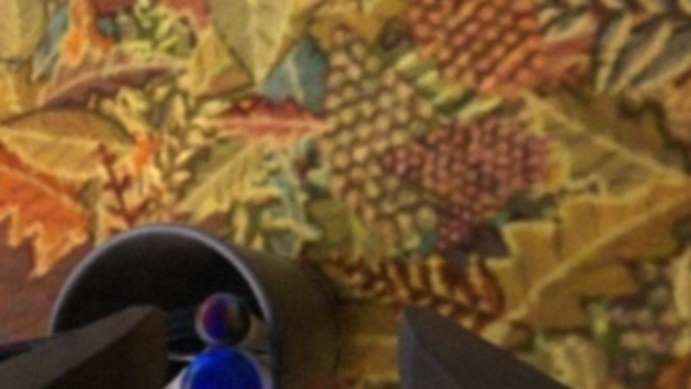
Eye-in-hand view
Q: Which is nearest the camera out of the point at [148, 324] and the pen near [224, 317]? Answer in a sentence.
A: From the camera's viewpoint, the closer of the point at [148, 324] and the pen near [224, 317] is the point at [148, 324].
Q: Which sits further from the lens, the point at [291, 273] or the point at [381, 98]? Answer in a sentence.
A: From the camera's viewpoint, the farther of the point at [381, 98] and the point at [291, 273] is the point at [381, 98].
Q: What is the direct line distance between the pen near [224, 317] and the point at [381, 98]? Answer in a sentence.
A: The actual distance between the pen near [224, 317] and the point at [381, 98] is close to 16.0 cm.
Q: Checking: how far is the point at [39, 8] from my camera right now? Answer in a sentence.
A: The distance between the lens and the point at [39, 8] is 31.6 cm.
